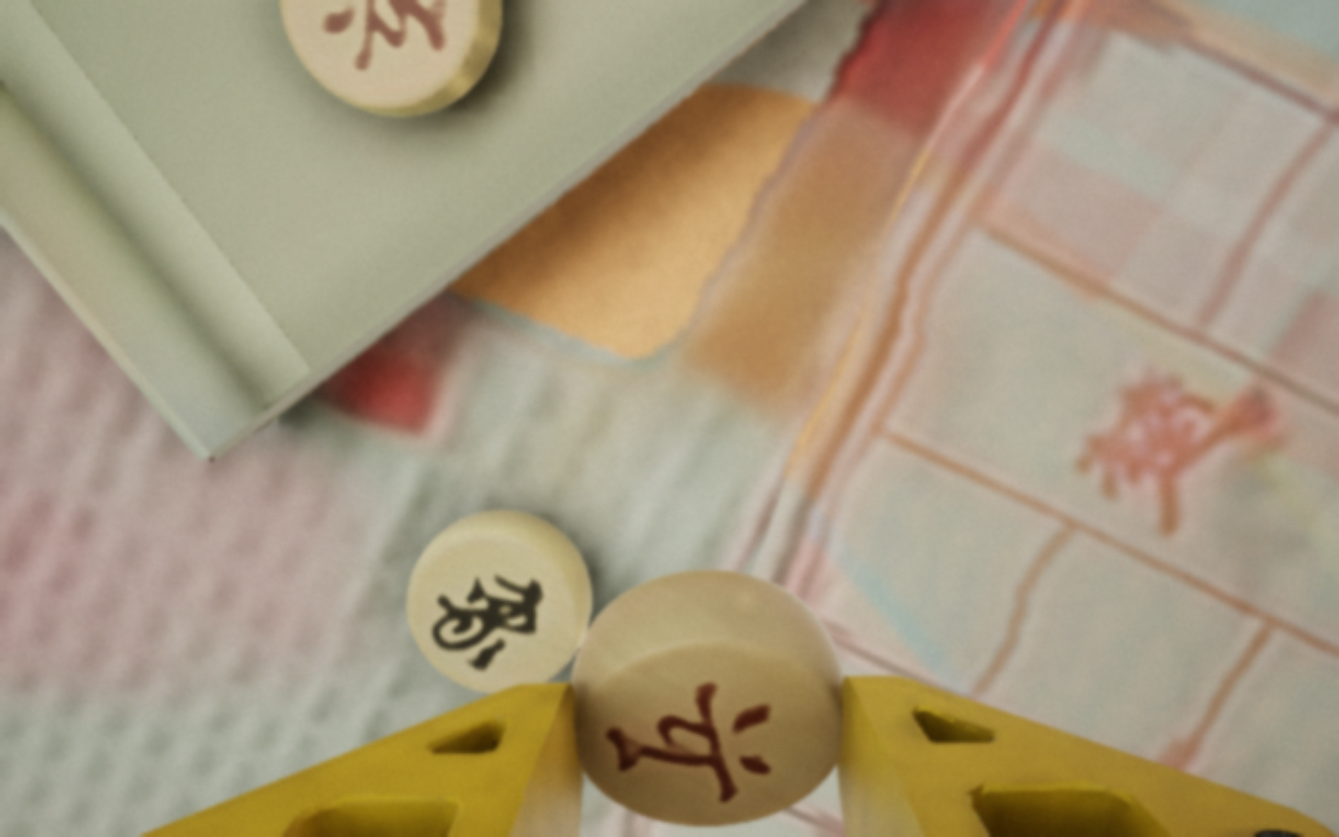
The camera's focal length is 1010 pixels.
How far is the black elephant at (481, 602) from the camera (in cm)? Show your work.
Real size ≈ 2.7 cm
Endpoints: (408, 617), (589, 582)
Apparent size = √((589 - 408)² + (617 - 582)²) = 184 px
Distance from the camera = focal length · real size / apparent size = 1010 · 2.7 / 184 = 14.8 cm
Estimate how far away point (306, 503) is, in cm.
15.4
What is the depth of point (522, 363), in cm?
14.4
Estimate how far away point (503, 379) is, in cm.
14.5
